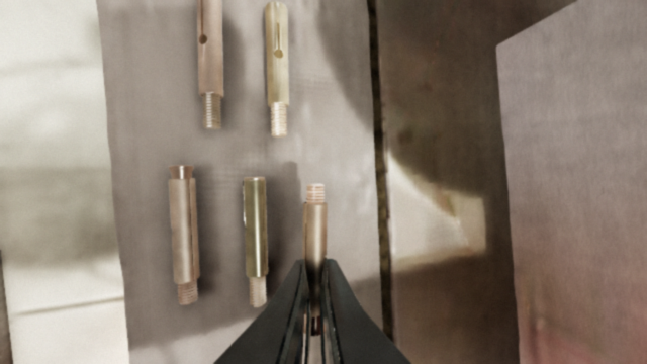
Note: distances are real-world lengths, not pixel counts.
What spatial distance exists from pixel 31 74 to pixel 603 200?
33.0 centimetres

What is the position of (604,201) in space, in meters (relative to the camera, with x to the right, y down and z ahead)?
(0.128, 0.009, 0.111)

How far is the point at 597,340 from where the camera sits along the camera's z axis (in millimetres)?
119

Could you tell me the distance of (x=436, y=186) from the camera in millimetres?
143

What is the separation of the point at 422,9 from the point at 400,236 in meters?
0.129

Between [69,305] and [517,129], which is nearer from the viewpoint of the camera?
[517,129]

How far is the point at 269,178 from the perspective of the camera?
11.9cm

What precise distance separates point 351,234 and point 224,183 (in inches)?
2.72

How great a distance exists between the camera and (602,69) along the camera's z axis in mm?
106

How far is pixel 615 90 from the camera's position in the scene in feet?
0.338

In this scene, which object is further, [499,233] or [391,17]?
[499,233]

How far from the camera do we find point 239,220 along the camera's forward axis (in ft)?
0.382

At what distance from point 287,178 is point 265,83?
47 millimetres

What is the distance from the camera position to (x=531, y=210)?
0.466 ft

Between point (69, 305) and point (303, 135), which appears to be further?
point (69, 305)

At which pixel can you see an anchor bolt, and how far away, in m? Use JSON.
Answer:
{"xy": [209, 37], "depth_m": 0.102}

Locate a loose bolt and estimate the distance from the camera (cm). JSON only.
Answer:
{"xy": [254, 187], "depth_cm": 10.8}

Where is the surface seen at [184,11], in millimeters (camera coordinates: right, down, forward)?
(-62, -76, 109)

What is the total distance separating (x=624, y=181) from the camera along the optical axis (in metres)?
0.104
